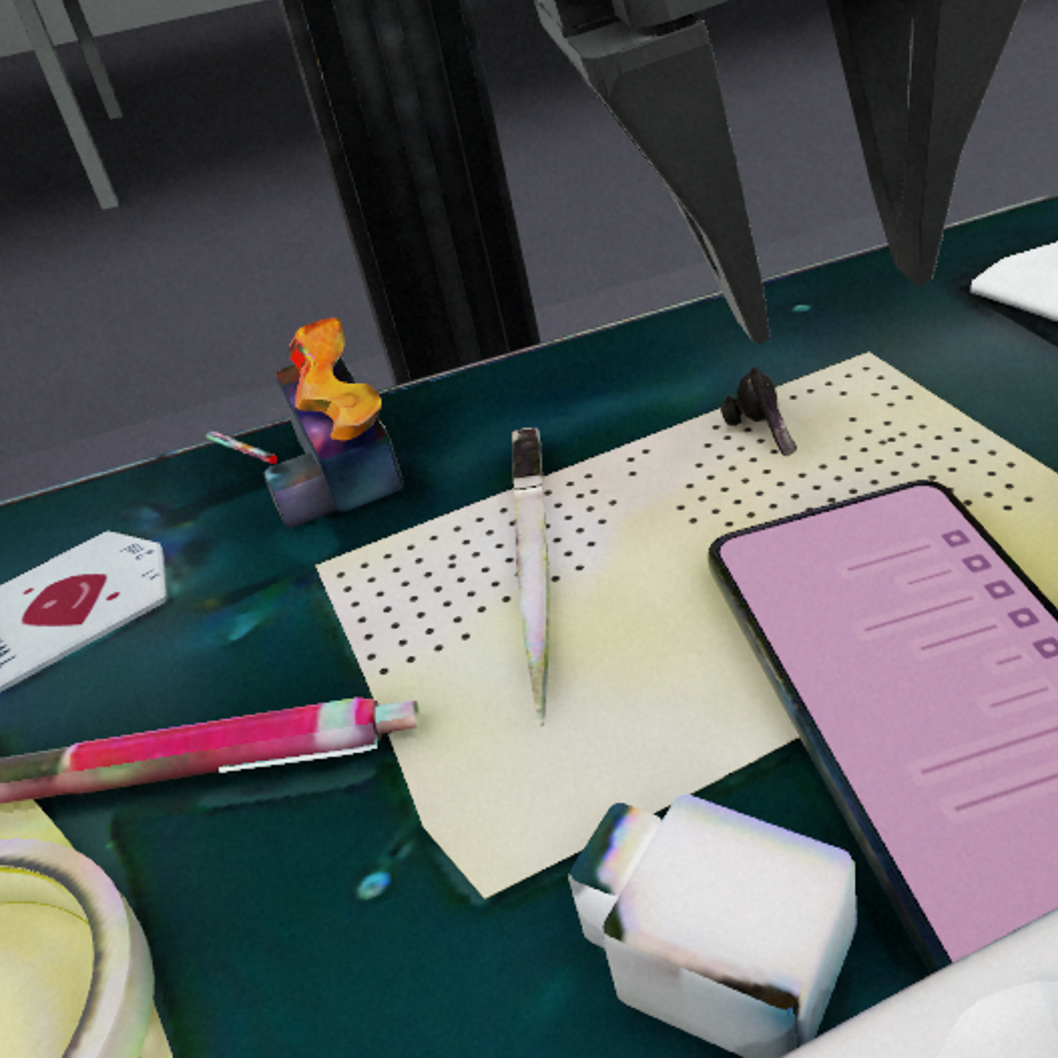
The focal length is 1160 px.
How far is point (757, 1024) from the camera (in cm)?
21.3
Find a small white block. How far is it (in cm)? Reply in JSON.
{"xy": [725, 898], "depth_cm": 22.5}
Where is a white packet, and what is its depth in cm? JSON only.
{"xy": [93, 573], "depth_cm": 38.0}
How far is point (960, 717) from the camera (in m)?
0.274
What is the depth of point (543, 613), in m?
0.326
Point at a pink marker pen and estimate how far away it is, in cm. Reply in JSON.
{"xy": [21, 777], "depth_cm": 29.6}
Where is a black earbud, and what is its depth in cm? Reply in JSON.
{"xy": [751, 394], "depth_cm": 38.9}
